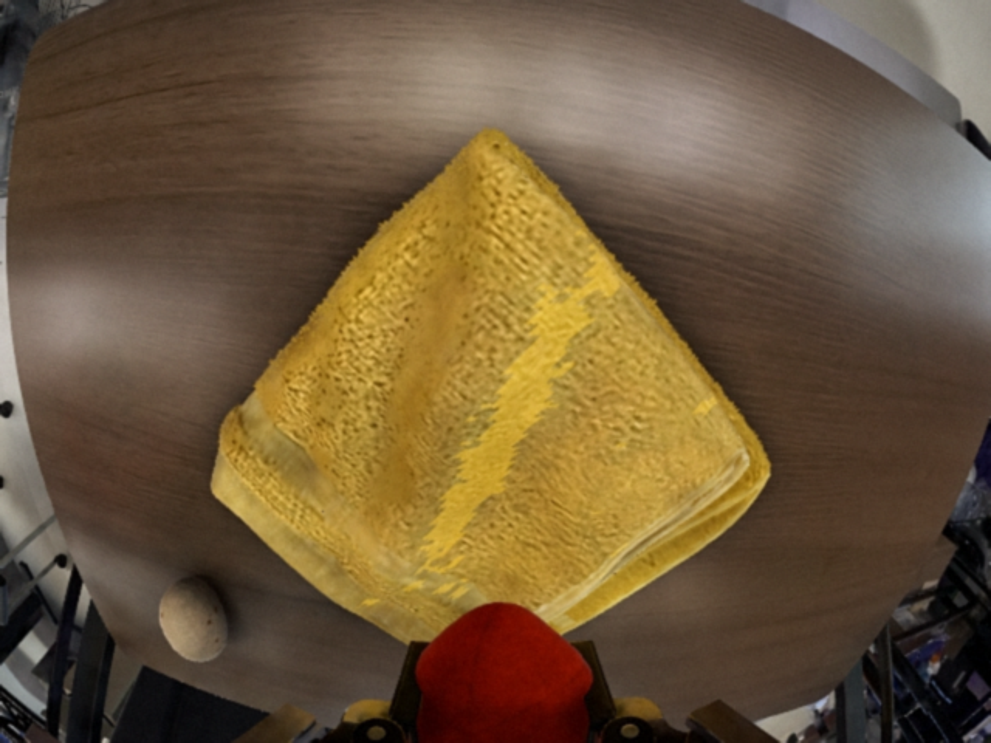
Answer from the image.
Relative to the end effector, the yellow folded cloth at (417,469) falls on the left.
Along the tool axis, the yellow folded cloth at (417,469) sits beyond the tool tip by 23 mm.
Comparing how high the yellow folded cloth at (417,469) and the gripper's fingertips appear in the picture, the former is higher.
